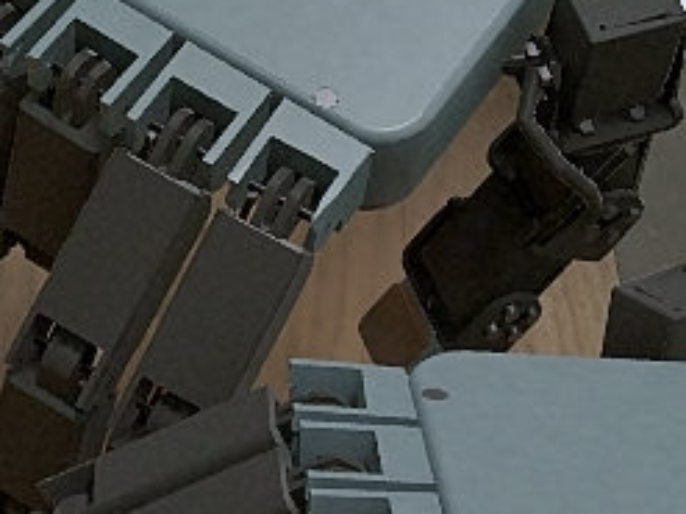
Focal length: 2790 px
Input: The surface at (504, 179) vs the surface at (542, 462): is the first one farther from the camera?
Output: yes
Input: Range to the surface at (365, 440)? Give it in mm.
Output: 523 millimetres
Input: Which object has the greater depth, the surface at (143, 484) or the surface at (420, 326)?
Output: the surface at (420, 326)
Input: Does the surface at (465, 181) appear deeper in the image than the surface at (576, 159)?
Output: yes
